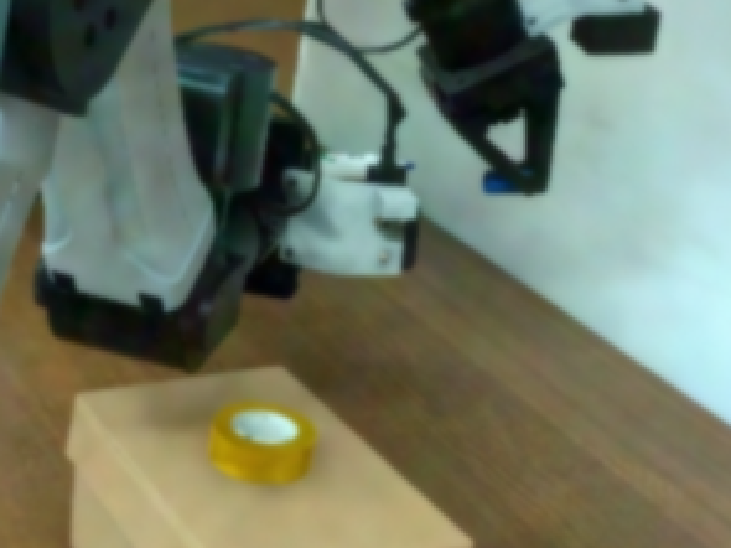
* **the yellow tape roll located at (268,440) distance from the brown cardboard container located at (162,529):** 9 centimetres.
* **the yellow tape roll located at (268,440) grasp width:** 5 centimetres.
